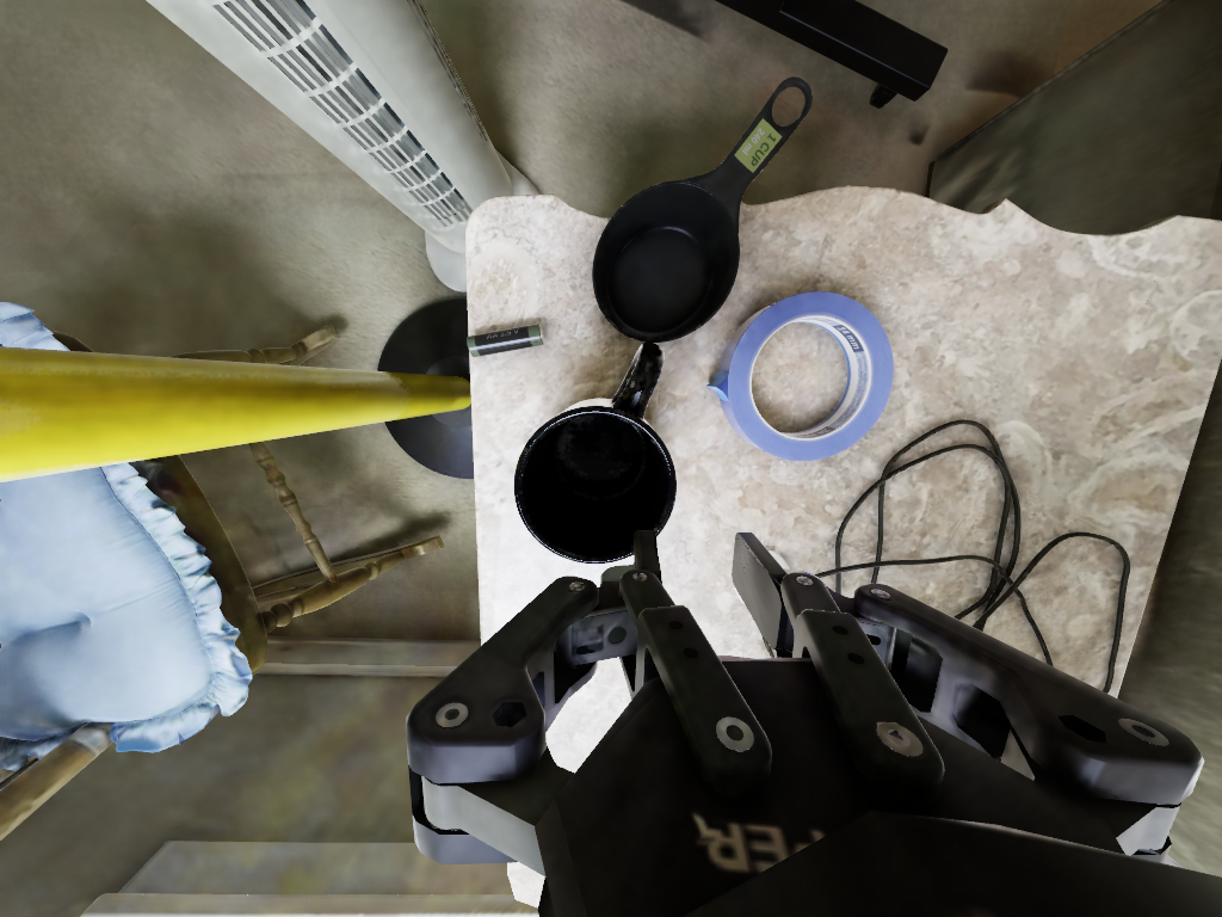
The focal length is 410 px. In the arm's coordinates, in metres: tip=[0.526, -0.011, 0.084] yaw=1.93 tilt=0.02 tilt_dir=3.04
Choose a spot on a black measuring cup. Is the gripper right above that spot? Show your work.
Black measuring cup: at (648, 289)
Going straight down, the gripper lands at: (653, 474)
Error right in the picture: about -0.010 m
Error up in the picture: about 0.128 m
Picture right, in the arm's axes = (cos(yaw), sin(yaw)) = (cos(1.93), sin(1.93)) = (-0.352, 0.936)
Picture up, in the arm's axes = (-sin(yaw), cos(yaw)) = (-0.936, -0.352)
Move = error right * picture right + error up * picture up = -0.010 * (-0.352, 0.936) + 0.128 * (-0.936, -0.352) = (-0.116, -0.054) m
New position = tip + move = (0.526, -0.011) + (-0.116, -0.054) = (0.410, -0.065) m
Length of the move = sqrt((-0.116)^2 + (-0.054)^2) = 0.128 m
Lined up (within 0.02 m)? 0.128 >= 0.02, so no
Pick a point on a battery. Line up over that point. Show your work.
Battery: at (495, 340)
Going straight down, the gripper lands at: (653, 474)
Error right in the picture: about -0.110 m
Error up in the picture: about 0.091 m
Picture right, in the arm's axes = (cos(yaw), sin(yaw)) = (cos(1.93), sin(1.93)) = (-0.352, 0.936)
Picture up, in the arm's axes = (-sin(yaw), cos(yaw)) = (-0.936, -0.352)
Move = error right * picture right + error up * picture up = -0.110 * (-0.352, 0.936) + 0.091 * (-0.936, -0.352) = (-0.046, -0.135) m
New position = tip + move = (0.526, -0.011) + (-0.046, -0.135) = (0.480, -0.146) m
Length of the move = sqrt((-0.046)^2 + (-0.135)^2) = 0.143 m
Lined up already (within 0.02 m)? 0.143 >= 0.02, so no
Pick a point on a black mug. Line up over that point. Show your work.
Black mug: at (562, 499)
Going straight down, the gripper lands at: (653, 474)
Error right in the picture: about -0.065 m
Error up in the picture: about -0.013 m
Picture right, in the arm's axes = (cos(yaw), sin(yaw)) = (cos(1.93), sin(1.93)) = (-0.352, 0.936)
Picture up, in the arm's axes = (-sin(yaw), cos(yaw)) = (-0.936, -0.352)
Move = error right * picture right + error up * picture up = -0.065 * (-0.352, 0.936) + (-0.013) * (-0.936, -0.352) = (0.035, -0.056) m
New position = tip + move = (0.526, -0.011) + (0.035, -0.056) = (0.561, -0.067) m
Length of the move = sqrt(0.035^2 + (-0.056)^2) = 0.066 m
Lined up already (within 0.02 m)? 0.066 >= 0.02, so no
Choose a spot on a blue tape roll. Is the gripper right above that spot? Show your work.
Blue tape roll: at (865, 381)
Going straight down, the gripper lands at: (653, 474)
Error right in the picture: about 0.134 m
Error up in the picture: about 0.072 m
Picture right, in the arm's axes = (cos(yaw), sin(yaw)) = (cos(1.93), sin(1.93)) = (-0.352, 0.936)
Picture up, in the arm's axes = (-sin(yaw), cos(yaw)) = (-0.936, -0.352)
Move = error right * picture right + error up * picture up = 0.134 * (-0.352, 0.936) + 0.072 * (-0.936, -0.352) = (-0.115, 0.100) m
New position = tip + move = (0.526, -0.011) + (-0.115, 0.100) = (0.411, 0.089) m
Length of the move = sqrt((-0.115)^2 + 0.100^2) = 0.152 m
Lined up (within 0.02 m)? 0.152 >= 0.02, so no
